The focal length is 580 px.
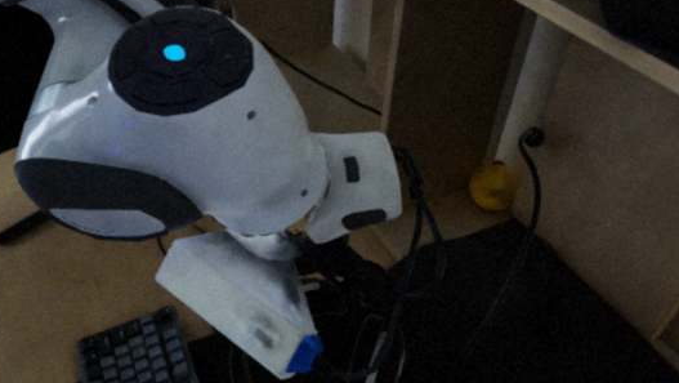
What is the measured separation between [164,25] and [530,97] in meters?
0.783

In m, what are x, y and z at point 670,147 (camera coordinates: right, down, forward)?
(0.409, -0.054, 0.707)

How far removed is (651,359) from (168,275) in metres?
0.685

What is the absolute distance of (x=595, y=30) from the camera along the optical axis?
49.2cm

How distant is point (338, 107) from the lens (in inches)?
48.70

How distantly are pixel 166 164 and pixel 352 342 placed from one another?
0.560 meters

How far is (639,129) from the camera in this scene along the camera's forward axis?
73.9cm

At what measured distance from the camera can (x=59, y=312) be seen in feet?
2.716

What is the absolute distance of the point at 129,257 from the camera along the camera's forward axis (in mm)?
913

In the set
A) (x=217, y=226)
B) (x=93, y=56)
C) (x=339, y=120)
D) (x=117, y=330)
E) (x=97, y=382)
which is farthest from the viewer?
(x=339, y=120)

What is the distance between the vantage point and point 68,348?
78.4cm

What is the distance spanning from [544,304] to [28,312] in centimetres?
74.0

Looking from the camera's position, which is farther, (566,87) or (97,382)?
(566,87)

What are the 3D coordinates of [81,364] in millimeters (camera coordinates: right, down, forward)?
(-330, 222, 746)

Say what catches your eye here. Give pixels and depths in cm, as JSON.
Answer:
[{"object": "yellow rubber duck", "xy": [497, 196], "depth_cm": 99.0}]

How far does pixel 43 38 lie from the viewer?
2.709 feet

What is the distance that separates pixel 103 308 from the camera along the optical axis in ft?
2.744

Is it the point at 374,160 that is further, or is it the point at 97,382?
the point at 97,382
